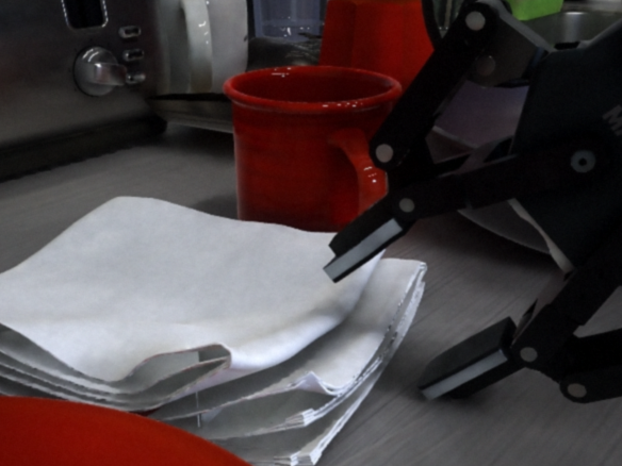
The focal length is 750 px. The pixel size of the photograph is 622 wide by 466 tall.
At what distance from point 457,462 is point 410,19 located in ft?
1.250

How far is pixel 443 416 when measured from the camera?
26.4 cm

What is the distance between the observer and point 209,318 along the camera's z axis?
1.001 feet

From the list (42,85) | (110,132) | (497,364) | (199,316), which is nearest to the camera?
(497,364)

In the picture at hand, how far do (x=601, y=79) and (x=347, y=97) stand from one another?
0.758 feet

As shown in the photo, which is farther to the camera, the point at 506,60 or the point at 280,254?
the point at 280,254

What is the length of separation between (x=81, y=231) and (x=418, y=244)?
0.172 m

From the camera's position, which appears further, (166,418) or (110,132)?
(110,132)

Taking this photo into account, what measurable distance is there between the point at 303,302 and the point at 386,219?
66 mm

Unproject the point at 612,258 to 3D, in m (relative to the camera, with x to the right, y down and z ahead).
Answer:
(0.088, 0.007, 0.216)

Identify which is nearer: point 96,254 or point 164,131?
point 96,254

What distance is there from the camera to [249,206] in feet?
1.275

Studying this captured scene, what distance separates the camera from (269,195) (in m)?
0.376

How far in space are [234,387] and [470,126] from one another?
34.5 cm

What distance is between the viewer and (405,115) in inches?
9.11

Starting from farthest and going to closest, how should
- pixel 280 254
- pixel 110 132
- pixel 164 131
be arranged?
pixel 164 131 → pixel 110 132 → pixel 280 254

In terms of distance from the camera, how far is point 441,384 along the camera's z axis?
0.264 metres

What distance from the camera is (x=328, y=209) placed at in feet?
1.225

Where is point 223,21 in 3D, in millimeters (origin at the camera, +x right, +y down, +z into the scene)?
(-72, -172, 613)

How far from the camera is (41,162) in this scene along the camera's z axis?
1.662ft

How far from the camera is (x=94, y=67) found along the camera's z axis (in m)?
0.490

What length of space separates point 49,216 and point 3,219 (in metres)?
0.025

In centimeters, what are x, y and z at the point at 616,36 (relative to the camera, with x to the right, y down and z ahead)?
(8.2, -5.3, 20.1)
